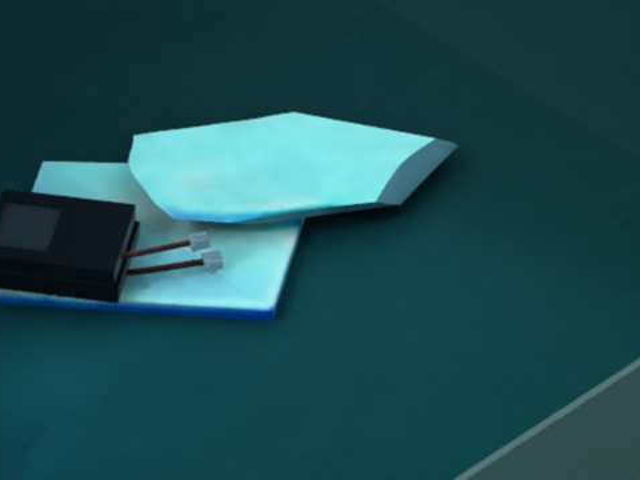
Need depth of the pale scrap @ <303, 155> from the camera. 51.9 cm
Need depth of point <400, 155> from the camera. 52.9 cm
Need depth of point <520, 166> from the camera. 54.8 cm
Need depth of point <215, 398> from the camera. 47.6 cm
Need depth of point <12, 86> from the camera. 56.4 cm
